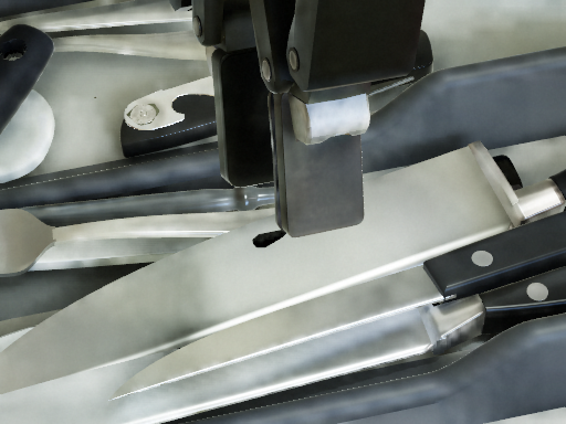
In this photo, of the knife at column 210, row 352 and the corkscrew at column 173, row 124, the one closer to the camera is the knife.
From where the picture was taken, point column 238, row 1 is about 392 mm away.
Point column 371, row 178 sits 535 mm from the camera.
